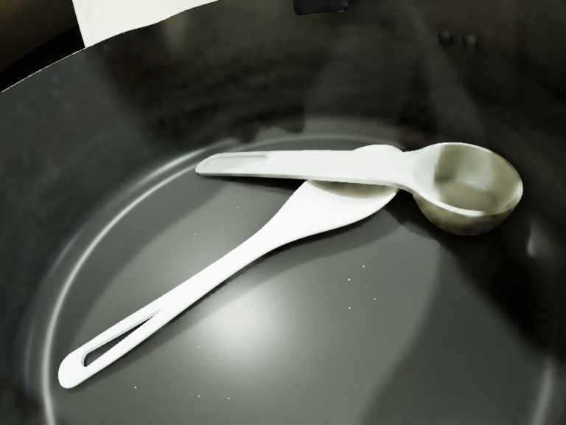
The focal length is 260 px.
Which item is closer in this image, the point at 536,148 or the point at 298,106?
the point at 536,148

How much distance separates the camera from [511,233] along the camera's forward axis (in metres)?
0.06

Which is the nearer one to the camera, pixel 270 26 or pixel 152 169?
pixel 270 26

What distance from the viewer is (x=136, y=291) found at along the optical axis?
0.252 ft

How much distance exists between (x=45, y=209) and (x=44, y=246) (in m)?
0.02

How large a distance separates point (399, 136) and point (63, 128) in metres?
0.17

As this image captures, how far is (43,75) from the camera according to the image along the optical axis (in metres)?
0.07

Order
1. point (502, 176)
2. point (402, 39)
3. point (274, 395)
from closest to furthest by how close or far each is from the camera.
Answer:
point (274, 395)
point (502, 176)
point (402, 39)

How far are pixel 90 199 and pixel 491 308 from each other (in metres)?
0.17

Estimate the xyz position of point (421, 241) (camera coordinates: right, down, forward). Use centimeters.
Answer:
(4.4, 0.9, 7.2)

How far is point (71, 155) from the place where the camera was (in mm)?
94

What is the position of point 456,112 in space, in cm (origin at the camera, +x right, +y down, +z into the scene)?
(7.3, -4.2, 8.5)

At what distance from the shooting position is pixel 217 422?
0.04 m

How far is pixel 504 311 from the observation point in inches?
1.86

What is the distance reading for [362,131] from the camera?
129 millimetres

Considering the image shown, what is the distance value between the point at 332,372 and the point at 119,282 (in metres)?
0.08

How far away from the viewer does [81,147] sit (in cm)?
9.8

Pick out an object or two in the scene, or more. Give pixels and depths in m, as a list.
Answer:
- white spoon (317, 204): 0.092 m
- measuring spoon (454, 186): 0.083 m
